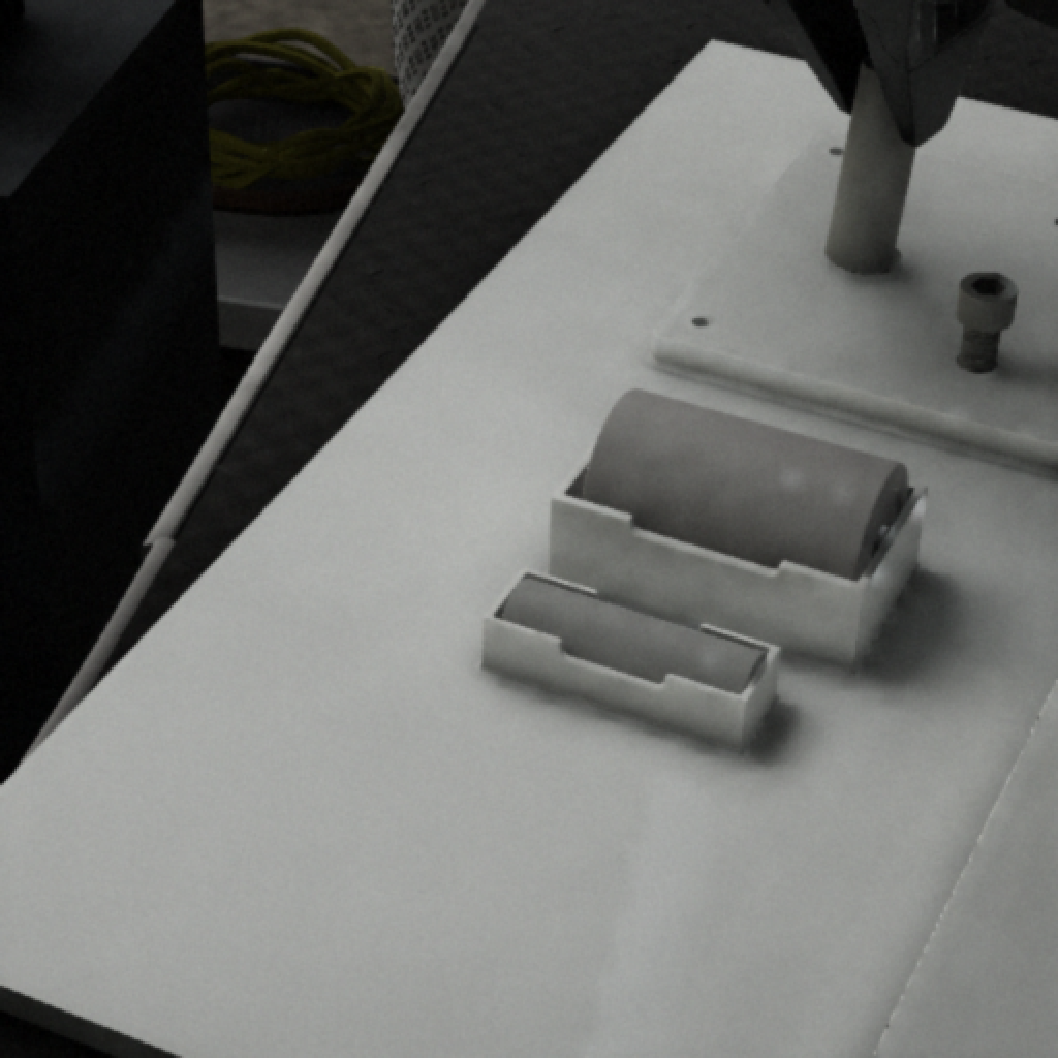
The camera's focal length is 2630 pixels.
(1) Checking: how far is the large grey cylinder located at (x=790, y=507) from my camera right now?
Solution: Approximately 505 millimeters
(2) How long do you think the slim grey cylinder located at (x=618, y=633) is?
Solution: Approximately 50 millimeters
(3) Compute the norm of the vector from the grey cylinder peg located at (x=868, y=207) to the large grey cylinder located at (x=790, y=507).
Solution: Approximately 125 millimeters
